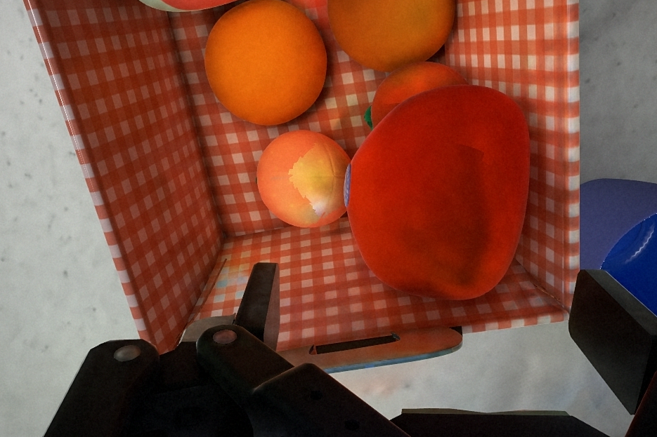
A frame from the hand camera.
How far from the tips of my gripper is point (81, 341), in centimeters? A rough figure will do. 25 centimetres
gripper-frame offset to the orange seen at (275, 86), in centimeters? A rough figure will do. 5 centimetres left, 5 centimetres up and 9 centimetres forward
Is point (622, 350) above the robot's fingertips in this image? nope
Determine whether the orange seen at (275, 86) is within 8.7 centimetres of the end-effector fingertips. nope
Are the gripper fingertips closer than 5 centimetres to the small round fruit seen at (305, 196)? nope
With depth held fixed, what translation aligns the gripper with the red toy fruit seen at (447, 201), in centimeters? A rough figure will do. 1 centimetre right and 2 centimetres up
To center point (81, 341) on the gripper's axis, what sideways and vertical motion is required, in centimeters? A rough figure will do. 18 centimetres left and 11 centimetres down
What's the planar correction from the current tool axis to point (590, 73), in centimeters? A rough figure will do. 10 centimetres right and 5 centimetres up
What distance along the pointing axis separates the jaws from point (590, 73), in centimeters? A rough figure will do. 13 centimetres
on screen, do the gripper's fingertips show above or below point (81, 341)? above
